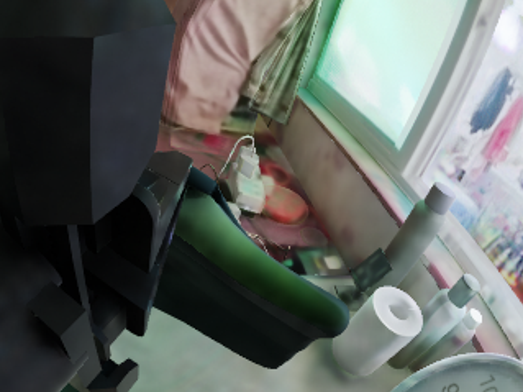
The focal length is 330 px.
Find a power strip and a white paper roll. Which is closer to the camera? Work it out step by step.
Power strip: at (241, 186), depth ≈ 87.4 cm
White paper roll: at (368, 345), depth ≈ 42.1 cm
Depths: 42.1 < 87.4
Closer to the camera: white paper roll
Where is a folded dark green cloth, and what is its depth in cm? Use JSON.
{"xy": [231, 291], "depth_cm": 19.1}
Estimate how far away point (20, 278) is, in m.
0.069
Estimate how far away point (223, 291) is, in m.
0.202
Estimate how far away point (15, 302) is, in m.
0.065
